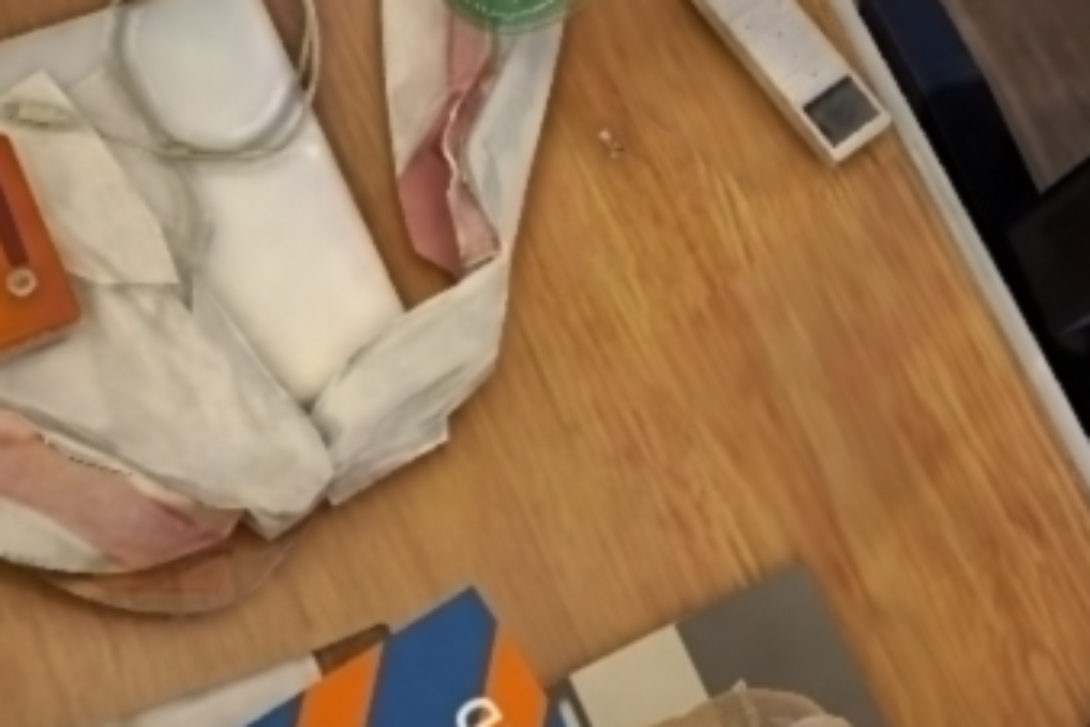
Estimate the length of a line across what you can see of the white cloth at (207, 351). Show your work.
Actual size ~ 23.5 cm
Opposite edges: (89, 77), (292, 546)
Apparent size = sqrt((292 - 89)**2 + (546 - 77)**2) = 511 px
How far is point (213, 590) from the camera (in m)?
0.84
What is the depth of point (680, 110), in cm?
100.0
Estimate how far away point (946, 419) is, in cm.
97.3
